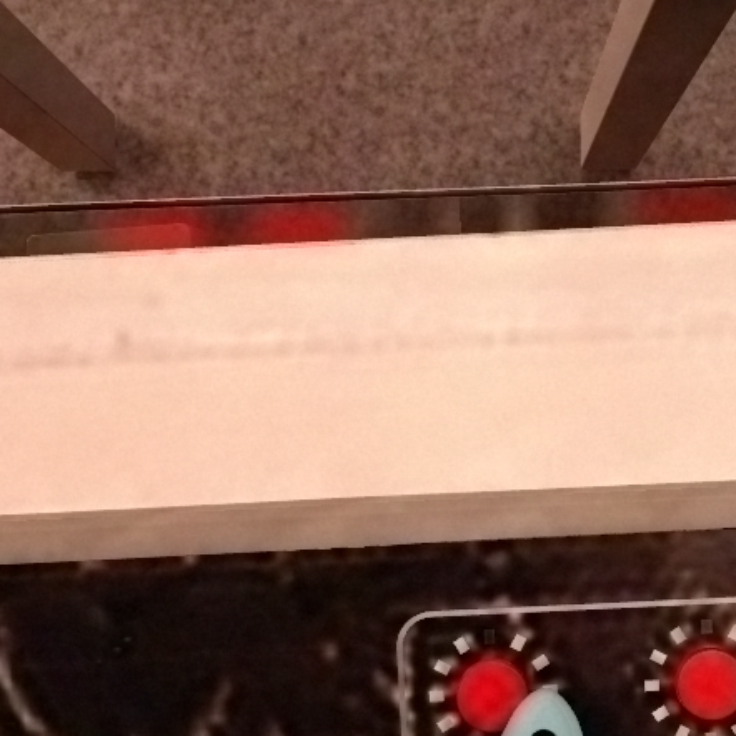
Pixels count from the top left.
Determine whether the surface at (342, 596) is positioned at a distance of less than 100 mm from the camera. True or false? False
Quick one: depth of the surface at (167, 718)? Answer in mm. 194
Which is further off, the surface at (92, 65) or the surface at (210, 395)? surface at (92, 65)
